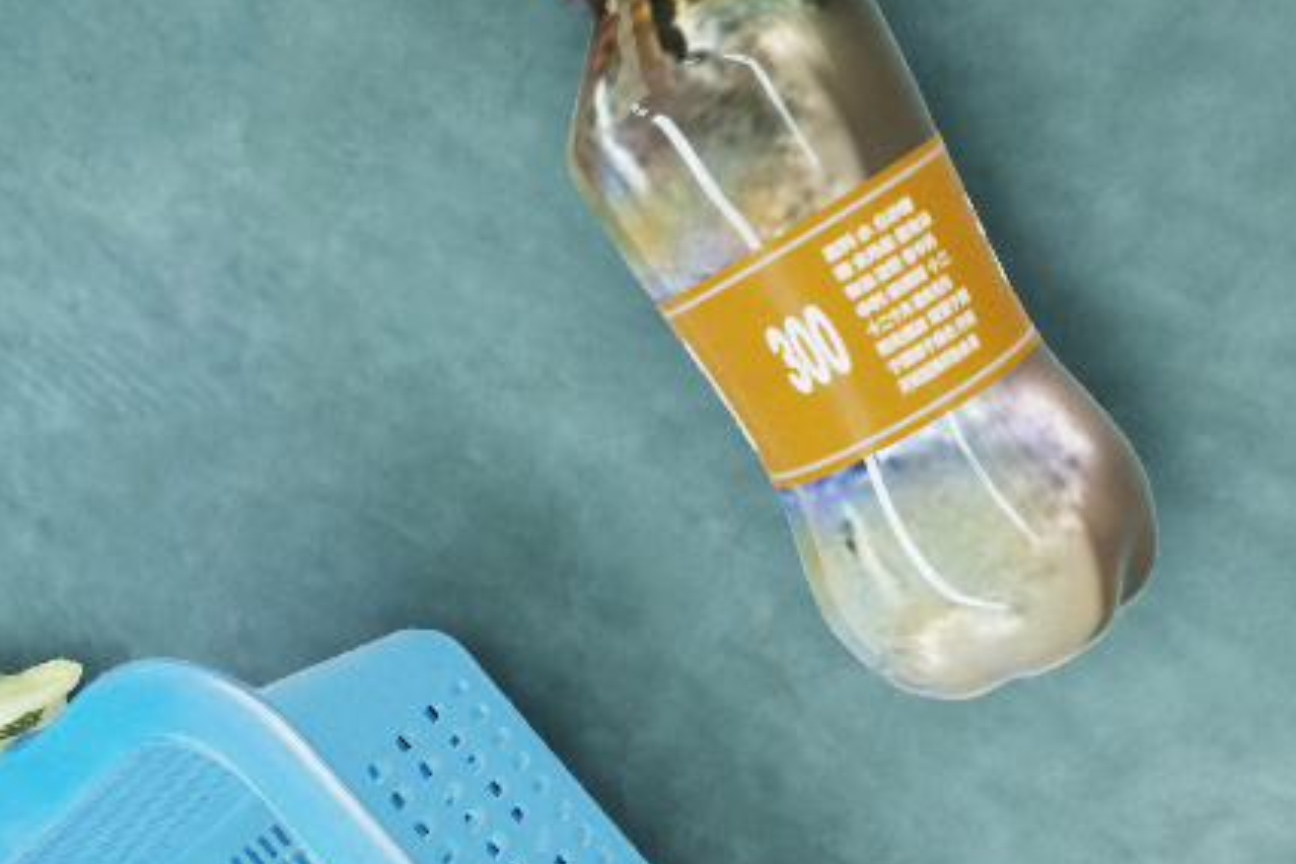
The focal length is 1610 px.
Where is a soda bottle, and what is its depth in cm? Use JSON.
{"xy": [929, 476], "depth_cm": 27.0}
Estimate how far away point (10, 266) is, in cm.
42.5
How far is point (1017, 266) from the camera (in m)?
0.30
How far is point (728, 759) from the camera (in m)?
0.38
